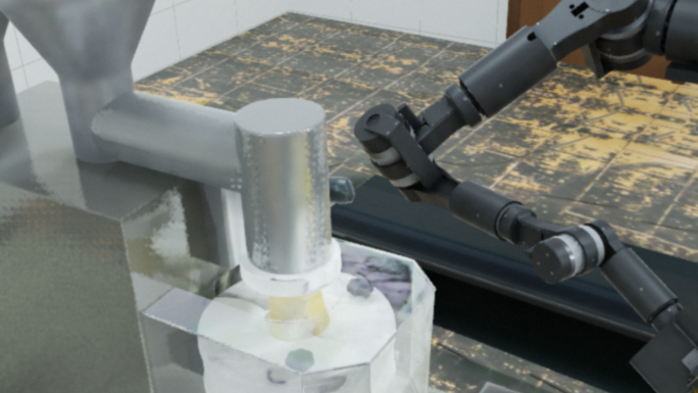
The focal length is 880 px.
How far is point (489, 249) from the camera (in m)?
2.69
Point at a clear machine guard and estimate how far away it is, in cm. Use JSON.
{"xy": [299, 375], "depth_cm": 94.4}
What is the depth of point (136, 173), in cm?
108.4
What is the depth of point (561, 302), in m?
2.44
